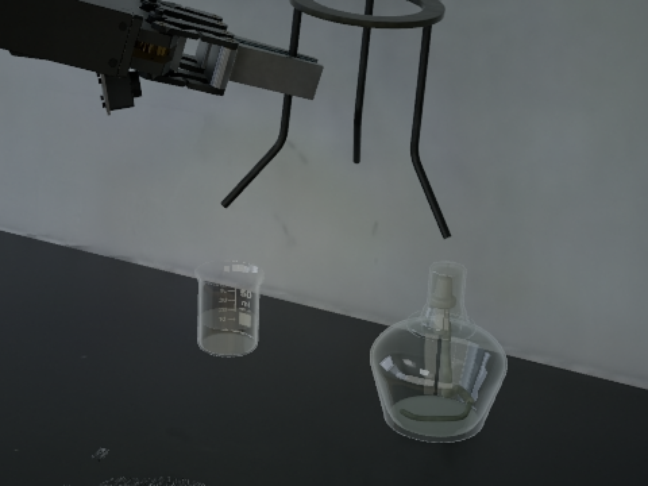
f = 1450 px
[INFO] camera proximity the clear glass beaker near (239, 286) vs the black metal tripod stand near (427, 18): The black metal tripod stand
[INFO] pixel (531, 482) distance from viewpoint: 93 cm
[INFO] which farther the clear glass alcohol lamp near (459, 386) vs pixel (29, 297): Pixel (29, 297)
[INFO] depth of pixel (497, 112): 108 cm
[INFO] pixel (446, 88) range from camera: 110 cm
[INFO] pixel (429, 69) distance to camera: 110 cm
